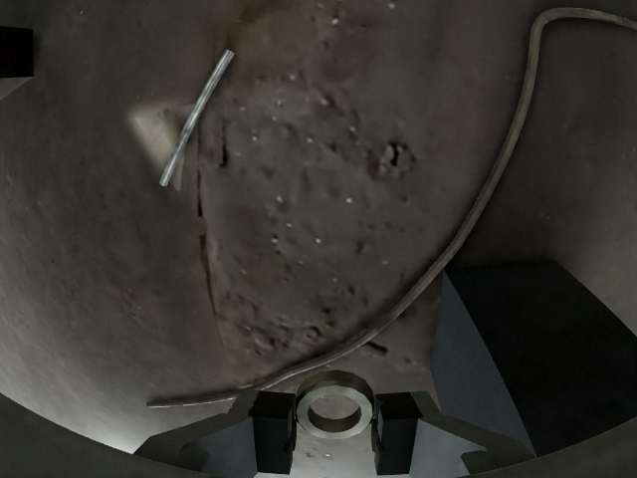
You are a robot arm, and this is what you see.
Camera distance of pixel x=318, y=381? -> Somewhere near 7.7 centimetres.
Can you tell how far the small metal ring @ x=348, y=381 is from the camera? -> Depth: 7.6 centimetres.
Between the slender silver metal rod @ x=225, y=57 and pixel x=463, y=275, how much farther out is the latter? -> Around 5.0 centimetres, I think.
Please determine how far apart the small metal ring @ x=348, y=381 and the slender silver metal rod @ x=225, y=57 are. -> Looks like 26.4 centimetres.
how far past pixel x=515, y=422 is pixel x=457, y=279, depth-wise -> Roughly 14.3 centimetres farther from the camera.
